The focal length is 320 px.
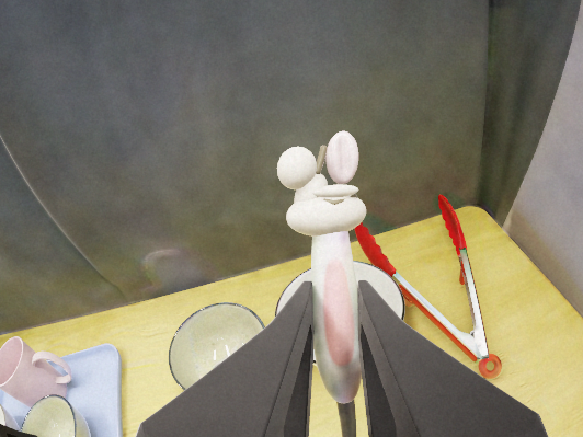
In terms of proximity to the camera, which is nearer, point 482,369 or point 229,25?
point 229,25

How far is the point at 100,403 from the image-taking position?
33.2 centimetres

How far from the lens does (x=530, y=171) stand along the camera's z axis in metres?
0.299

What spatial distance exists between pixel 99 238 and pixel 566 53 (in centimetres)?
53.3

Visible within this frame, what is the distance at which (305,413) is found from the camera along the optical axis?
81mm

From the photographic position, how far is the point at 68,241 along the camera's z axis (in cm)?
34.1

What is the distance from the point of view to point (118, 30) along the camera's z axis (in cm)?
21.0

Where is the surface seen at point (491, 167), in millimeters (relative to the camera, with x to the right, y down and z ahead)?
(302, -79, 421)

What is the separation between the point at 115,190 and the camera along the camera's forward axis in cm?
30.9

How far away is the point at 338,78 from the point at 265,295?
0.935 feet

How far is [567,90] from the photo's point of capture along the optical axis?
0.201m

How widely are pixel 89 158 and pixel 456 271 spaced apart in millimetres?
439

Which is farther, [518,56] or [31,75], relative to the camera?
[518,56]

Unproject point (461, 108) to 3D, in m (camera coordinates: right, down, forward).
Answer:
(0.195, -0.130, 0.325)

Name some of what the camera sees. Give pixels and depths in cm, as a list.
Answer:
- pink mug (31,369): 29.9 cm
- spoon (341,379): 10.3 cm

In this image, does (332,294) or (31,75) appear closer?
(332,294)

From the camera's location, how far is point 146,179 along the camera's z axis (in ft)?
1.037

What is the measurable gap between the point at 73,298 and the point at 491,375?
1.867 feet
